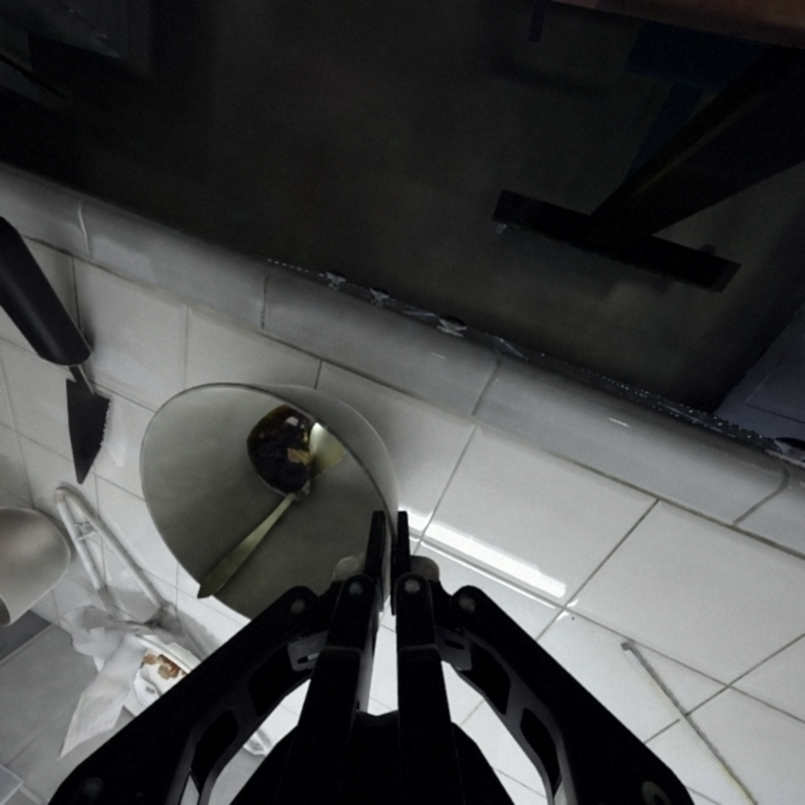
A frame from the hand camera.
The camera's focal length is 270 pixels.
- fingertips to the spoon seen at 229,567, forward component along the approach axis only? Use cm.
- 1 cm ahead.
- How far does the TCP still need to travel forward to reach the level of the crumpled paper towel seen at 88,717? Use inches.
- About 2 in.
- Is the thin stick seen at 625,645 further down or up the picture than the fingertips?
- In the picture, the thin stick seen at 625,645 appears further down.
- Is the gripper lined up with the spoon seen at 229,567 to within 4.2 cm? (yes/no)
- no
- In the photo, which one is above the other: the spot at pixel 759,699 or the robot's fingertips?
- The robot's fingertips appear above the spot at pixel 759,699 in the photo.
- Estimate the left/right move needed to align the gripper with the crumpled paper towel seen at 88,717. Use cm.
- Just about 31 cm to the left.
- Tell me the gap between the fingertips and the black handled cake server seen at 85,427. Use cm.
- Around 31 cm, I'd say.
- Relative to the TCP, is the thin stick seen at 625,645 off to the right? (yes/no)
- yes
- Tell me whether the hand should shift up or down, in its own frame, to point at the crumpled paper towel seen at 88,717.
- It's down in the gripper's frame.
